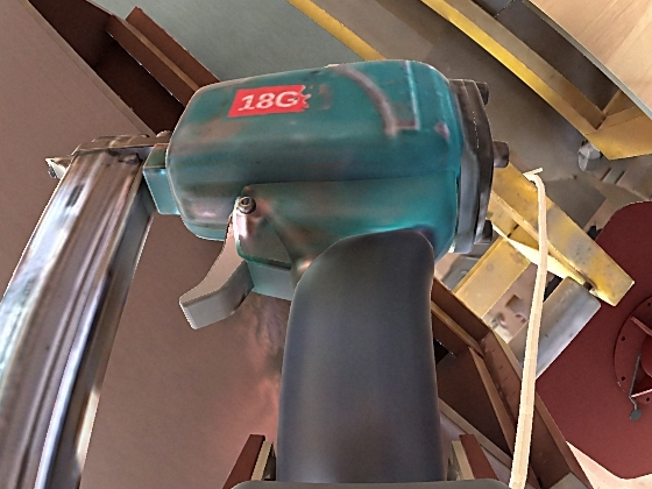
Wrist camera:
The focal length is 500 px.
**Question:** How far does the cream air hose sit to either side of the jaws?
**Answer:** 11.4 centimetres to the right to line up with the cream air hose.

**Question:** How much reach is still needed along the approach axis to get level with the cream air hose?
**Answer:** Roughly 20.6 centimetres.

